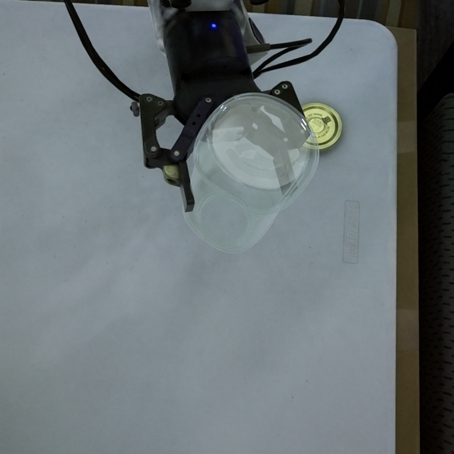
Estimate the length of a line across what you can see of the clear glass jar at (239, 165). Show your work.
Real size ~ 7.8 cm
Edges: (199, 132), (288, 206)
Apparent size = sqrt((288 - 199)**2 + (206 - 132)**2) = 116 px
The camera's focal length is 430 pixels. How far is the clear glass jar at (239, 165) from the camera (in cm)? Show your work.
Distance = focal length * real size / apparent size = 430 * 7.8 / 116 = 28.9 cm
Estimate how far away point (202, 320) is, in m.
0.486
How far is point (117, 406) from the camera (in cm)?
46.6
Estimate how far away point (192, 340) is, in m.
0.481
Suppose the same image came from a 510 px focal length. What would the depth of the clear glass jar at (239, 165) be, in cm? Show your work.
Distance = focal length * real size / apparent size = 510 * 7.8 / 116 = 34.3 cm
